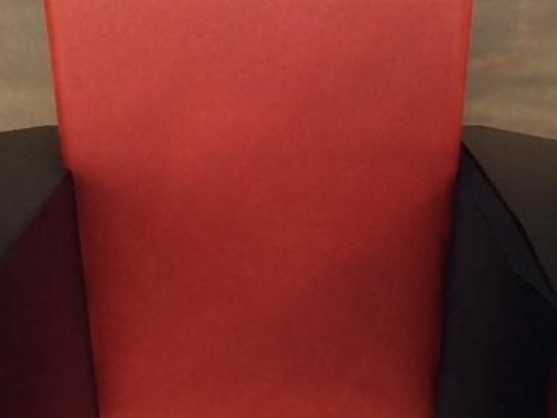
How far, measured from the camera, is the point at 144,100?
0.194 ft

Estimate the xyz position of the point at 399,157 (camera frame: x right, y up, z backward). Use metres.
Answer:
(0.009, 0.004, -0.060)

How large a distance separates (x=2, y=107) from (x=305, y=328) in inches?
3.46

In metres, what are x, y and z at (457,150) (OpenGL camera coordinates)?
(0.013, 0.004, -0.060)

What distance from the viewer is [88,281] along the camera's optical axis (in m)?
0.065

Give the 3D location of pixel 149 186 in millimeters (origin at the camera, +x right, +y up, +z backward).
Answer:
(-10, 2, -62)

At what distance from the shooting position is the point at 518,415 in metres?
0.047

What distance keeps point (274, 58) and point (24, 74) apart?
86 millimetres

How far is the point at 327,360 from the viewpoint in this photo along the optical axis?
68 millimetres

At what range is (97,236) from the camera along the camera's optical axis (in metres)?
0.064

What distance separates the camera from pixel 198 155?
0.200ft

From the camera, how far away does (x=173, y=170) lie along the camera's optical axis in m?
0.061

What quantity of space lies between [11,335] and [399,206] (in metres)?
0.030

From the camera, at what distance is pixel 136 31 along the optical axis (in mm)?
57

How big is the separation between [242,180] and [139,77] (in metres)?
0.011

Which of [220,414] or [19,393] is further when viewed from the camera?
[220,414]

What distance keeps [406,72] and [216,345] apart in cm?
2.7

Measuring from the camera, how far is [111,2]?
5.6cm
